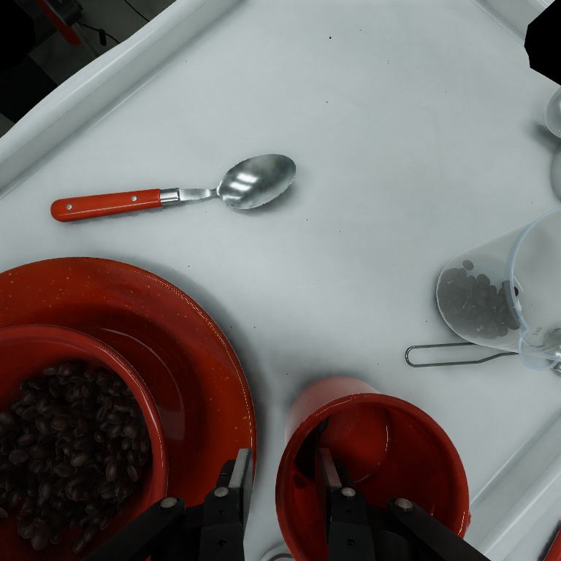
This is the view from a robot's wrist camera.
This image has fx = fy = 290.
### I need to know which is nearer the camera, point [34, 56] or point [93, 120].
Point [93, 120].

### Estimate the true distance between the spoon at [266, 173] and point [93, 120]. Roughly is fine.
6 in.

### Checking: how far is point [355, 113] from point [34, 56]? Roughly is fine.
56 in.

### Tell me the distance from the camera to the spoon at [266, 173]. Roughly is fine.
9 in.

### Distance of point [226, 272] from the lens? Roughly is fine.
9 in.

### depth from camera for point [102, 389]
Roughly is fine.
8 in.

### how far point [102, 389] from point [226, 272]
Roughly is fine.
5 in.

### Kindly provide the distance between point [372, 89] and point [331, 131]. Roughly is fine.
2 in.

